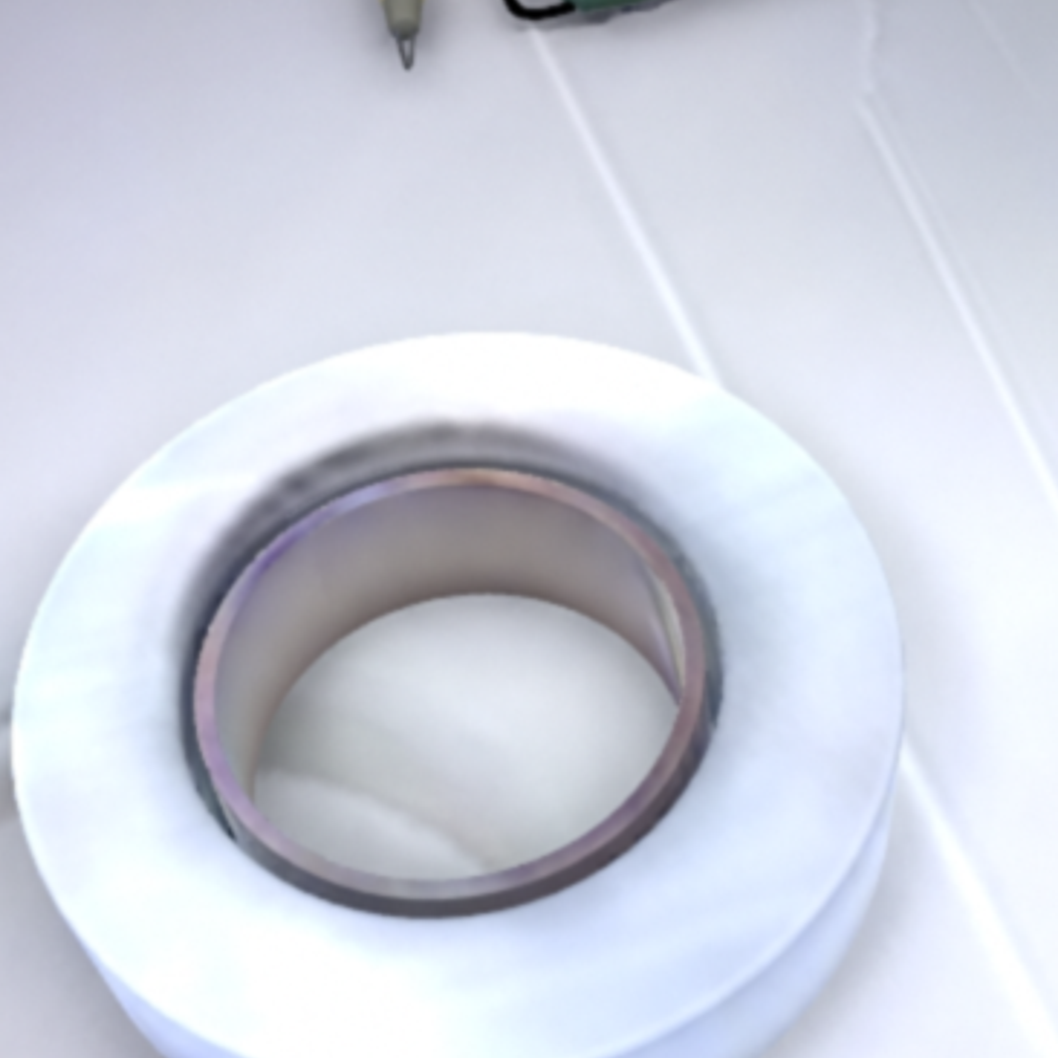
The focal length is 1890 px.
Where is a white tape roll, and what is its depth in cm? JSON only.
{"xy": [278, 935], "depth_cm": 28.1}
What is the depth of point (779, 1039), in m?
0.294
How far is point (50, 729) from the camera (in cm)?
30.6
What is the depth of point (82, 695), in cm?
30.9
